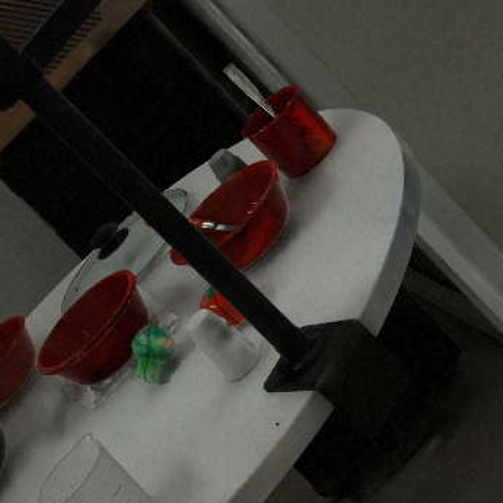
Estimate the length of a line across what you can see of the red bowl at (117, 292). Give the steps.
Real size: about 16.0 cm
Edge pixels: (38, 369), (132, 274)
Apparent size = sqrt((132 - 38)^2 + (369 - 274)^2) = 134 px
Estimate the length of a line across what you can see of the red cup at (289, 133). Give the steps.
Real size: about 7.9 cm
Edge pixels: (266, 157), (314, 109)
Apparent size = sqrt((314 - 266)^2 + (157 - 109)^2) = 68 px
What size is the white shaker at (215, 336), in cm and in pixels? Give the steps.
Real size: about 7.8 cm
Edge pixels: (194, 314), (250, 371)
Apparent size = sqrt((250 - 194)^2 + (371 - 314)^2) = 80 px
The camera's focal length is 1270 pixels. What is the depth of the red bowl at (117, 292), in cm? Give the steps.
Distance = focal length * real size / apparent size = 1270 * 16.0 / 134 = 151.6 cm
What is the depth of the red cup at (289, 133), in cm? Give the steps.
Distance = focal length * real size / apparent size = 1270 * 7.9 / 68 = 147.5 cm
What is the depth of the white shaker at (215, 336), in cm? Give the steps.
Distance = focal length * real size / apparent size = 1270 * 7.8 / 80 = 123.8 cm
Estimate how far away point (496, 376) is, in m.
2.256
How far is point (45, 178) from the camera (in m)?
2.044
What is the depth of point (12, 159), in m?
2.024
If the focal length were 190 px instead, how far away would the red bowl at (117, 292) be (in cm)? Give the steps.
Distance = focal length * real size / apparent size = 190 * 16.0 / 134 = 22.7 cm
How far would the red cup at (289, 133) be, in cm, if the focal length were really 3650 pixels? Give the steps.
Distance = focal length * real size / apparent size = 3650 * 7.9 / 68 = 424.0 cm
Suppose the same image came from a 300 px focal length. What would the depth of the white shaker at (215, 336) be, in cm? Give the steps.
Distance = focal length * real size / apparent size = 300 * 7.8 / 80 = 29.2 cm
